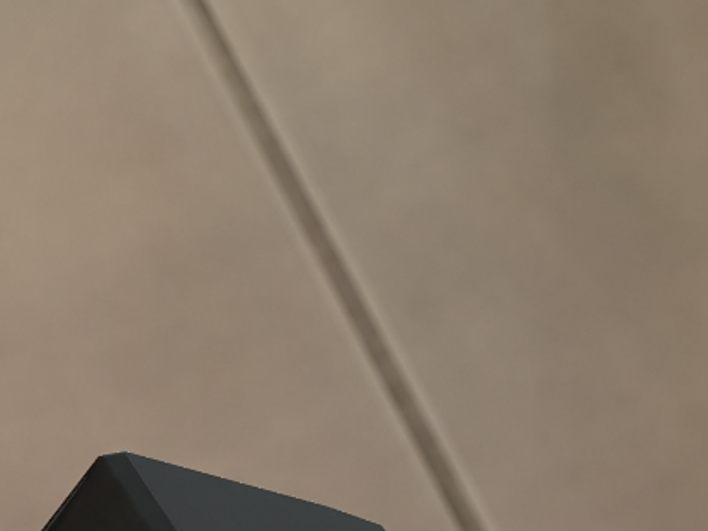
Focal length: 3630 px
depth to the surface at [101, 479] - 16 in.
the surface at [118, 506] depth value - 16 in.
the surface at [106, 497] camera range - 16 in.
depth to the surface at [137, 465] - 16 in.
the surface at [72, 504] depth - 16 in.
the surface at [165, 477] range from camera - 16 in.
the surface at [179, 504] depth (from camera) - 16 in.
